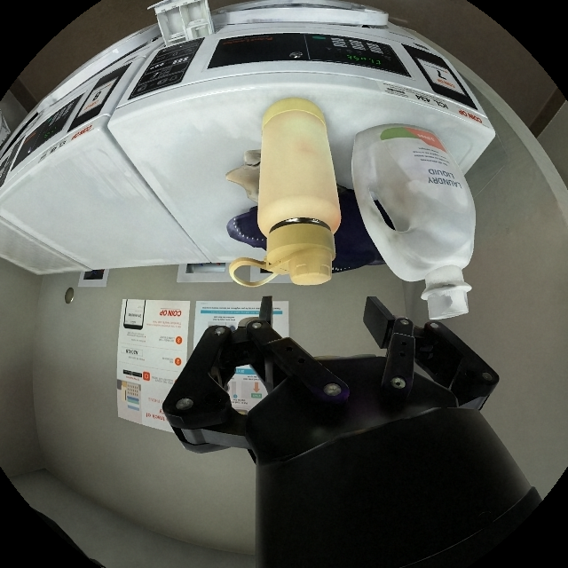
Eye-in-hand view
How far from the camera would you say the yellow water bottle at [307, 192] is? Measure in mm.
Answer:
204
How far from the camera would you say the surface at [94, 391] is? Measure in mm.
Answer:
840
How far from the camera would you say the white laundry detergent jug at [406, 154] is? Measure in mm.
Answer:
259
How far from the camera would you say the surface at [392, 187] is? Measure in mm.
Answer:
277
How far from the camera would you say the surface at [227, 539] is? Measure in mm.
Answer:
611
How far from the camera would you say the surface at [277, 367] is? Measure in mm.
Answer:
96
